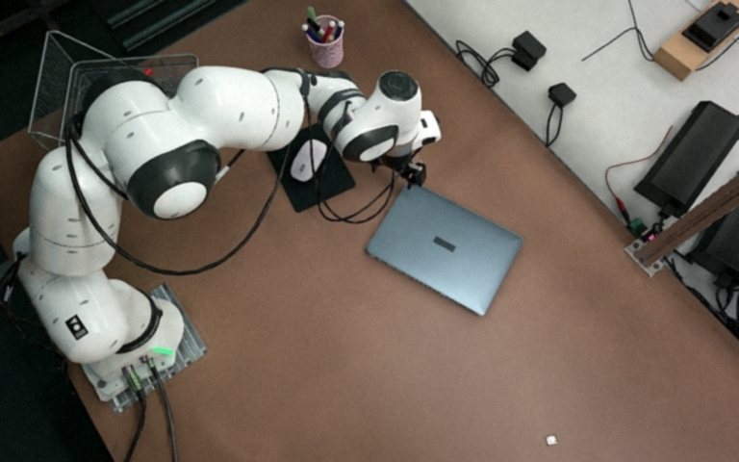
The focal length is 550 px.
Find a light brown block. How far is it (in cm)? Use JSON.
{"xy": [679, 52], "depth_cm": 139.5}
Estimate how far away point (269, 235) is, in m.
1.289
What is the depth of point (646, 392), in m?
1.138
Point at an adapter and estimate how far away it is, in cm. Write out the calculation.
Location: (523, 40)
Endpoints: (517, 35), (540, 58)
Apparent span = sqrt((540 - 517)^2 + (58 - 35)^2) = 33 px
True span ≈ 8.7 cm
Distance from the camera = focal length * true span / apparent span = 550 * 8.7 / 33 = 145.0 cm
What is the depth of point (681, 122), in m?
1.379
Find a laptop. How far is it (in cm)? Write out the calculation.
Location: (414, 247)
Endpoints: (385, 215), (504, 277)
Apparent span = sqrt((504 - 385)^2 + (277 - 215)^2) = 134 px
True span ≈ 30.3 cm
Distance from the camera = focal length * true span / apparent span = 550 * 30.3 / 134 = 124.4 cm
